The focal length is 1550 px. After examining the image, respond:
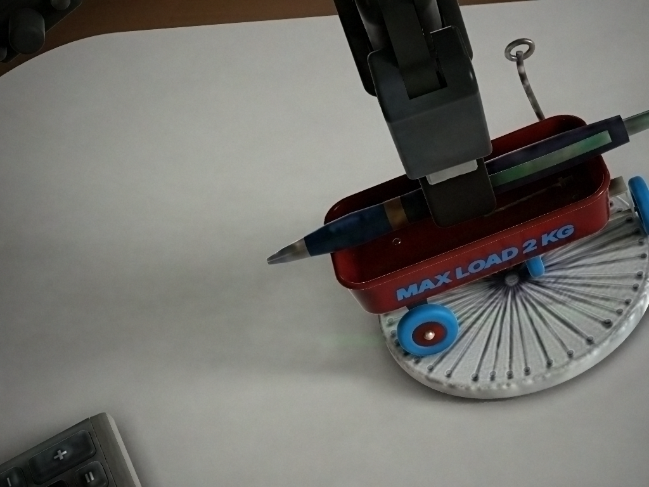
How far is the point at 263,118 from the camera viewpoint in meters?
0.701

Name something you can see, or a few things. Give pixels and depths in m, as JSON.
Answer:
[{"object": "blue pen", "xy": [599, 139], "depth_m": 0.517}]

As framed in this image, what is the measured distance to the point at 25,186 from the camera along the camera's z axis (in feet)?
2.394

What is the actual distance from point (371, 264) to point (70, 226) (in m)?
0.191

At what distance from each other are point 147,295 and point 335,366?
0.345 ft

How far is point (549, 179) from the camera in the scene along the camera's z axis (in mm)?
553

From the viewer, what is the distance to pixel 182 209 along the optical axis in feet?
2.212

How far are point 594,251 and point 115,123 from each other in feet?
0.907

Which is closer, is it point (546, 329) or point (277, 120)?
point (546, 329)

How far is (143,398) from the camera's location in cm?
59.8

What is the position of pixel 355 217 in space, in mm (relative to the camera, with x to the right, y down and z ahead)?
(11, -9, 532)

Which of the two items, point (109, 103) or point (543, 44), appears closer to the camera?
point (543, 44)

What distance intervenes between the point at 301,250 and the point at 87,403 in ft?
0.414

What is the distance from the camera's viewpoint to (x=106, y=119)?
29.39 inches

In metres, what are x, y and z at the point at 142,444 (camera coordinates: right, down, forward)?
(-0.068, 0.075, 0.580)

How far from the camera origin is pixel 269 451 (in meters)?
0.555

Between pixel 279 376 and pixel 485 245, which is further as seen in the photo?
pixel 279 376

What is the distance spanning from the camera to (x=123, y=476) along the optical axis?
0.555m
